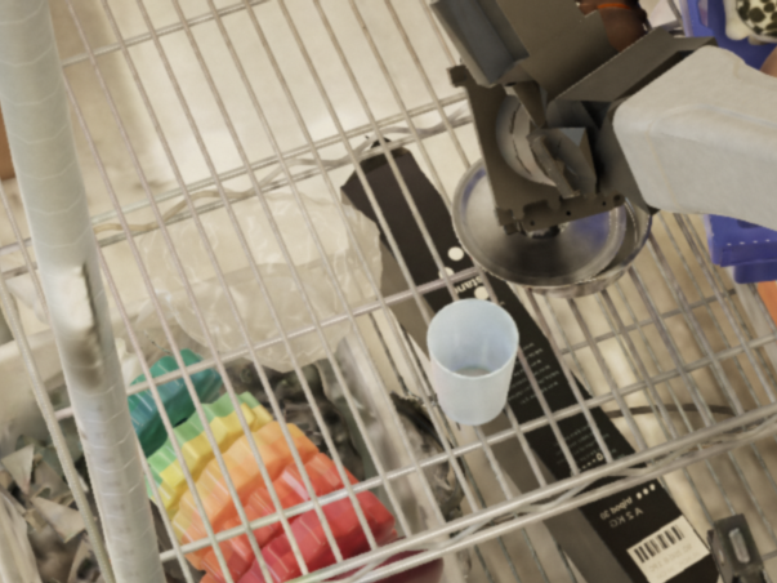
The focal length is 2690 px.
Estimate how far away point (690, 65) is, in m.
1.215
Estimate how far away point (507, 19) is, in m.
1.277
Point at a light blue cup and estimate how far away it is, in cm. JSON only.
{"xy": [474, 352], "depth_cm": 149.8}
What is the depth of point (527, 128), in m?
1.310
